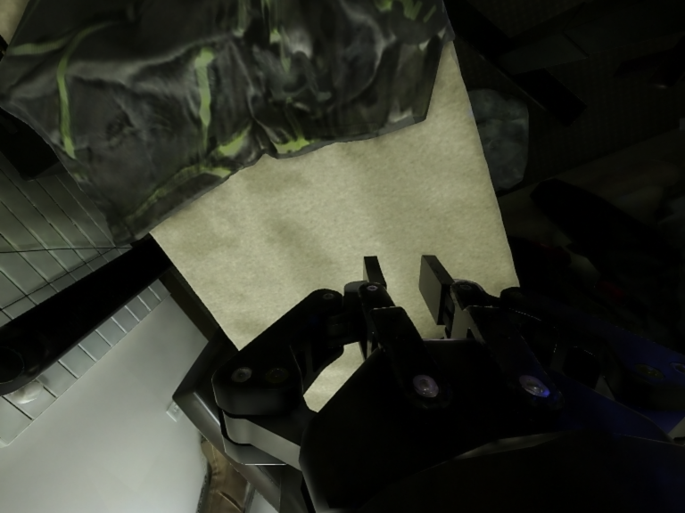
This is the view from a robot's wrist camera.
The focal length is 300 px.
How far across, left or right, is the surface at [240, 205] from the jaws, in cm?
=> 13.5 cm left
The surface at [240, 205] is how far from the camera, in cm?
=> 31.4 cm
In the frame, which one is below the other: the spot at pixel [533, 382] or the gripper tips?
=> the spot at pixel [533, 382]
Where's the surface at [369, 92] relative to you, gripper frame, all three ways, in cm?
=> 0.7 cm left, 10.6 cm up and 13.6 cm forward
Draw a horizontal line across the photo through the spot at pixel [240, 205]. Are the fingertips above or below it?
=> below
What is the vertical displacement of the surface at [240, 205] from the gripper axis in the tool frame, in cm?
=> 0.4 cm up
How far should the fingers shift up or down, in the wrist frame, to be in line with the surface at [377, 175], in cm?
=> 3.5 cm up
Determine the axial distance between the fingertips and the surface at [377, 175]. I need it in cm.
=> 14.4 cm
